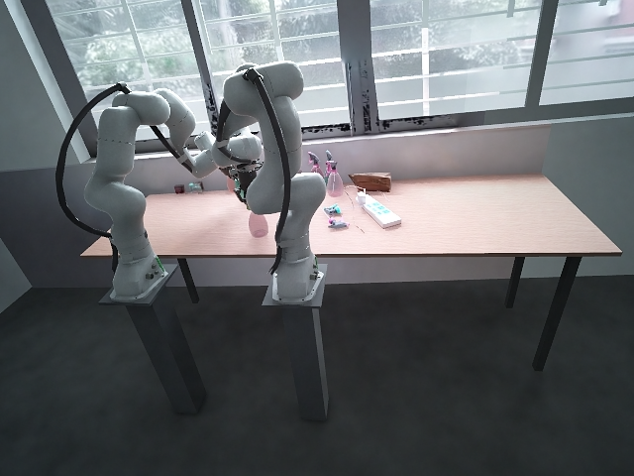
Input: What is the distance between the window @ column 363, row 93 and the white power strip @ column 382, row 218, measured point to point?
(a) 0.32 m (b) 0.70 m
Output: b
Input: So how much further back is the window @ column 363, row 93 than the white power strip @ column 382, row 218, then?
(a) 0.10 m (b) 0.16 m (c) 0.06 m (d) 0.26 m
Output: d
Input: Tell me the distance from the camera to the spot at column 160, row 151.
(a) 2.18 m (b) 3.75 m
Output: a
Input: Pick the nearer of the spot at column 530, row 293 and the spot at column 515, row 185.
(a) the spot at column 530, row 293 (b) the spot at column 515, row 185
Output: b
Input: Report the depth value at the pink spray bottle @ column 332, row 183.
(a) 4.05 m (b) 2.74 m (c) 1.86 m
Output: c
